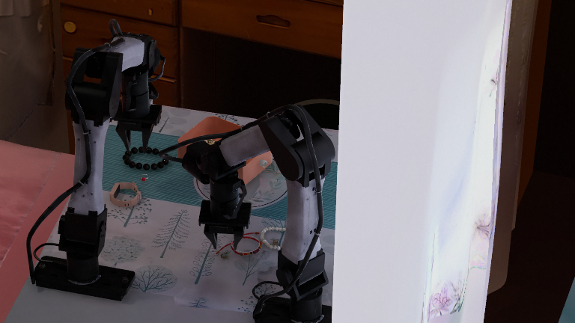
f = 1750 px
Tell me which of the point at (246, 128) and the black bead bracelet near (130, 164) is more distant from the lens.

the black bead bracelet near (130, 164)

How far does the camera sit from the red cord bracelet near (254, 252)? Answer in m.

3.60 metres

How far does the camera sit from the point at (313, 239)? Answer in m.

3.28 metres

